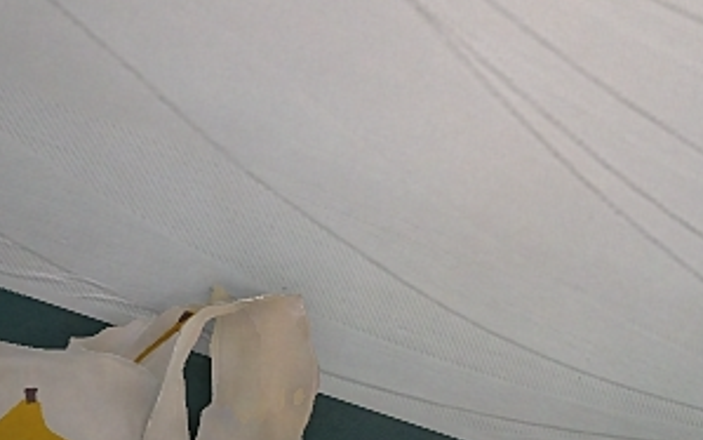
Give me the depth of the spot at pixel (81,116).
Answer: Around 24 in.
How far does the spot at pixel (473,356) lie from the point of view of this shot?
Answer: Around 28 in.
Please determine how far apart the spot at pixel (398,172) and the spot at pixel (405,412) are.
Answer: Around 6 in.
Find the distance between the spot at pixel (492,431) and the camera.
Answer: Around 29 in.
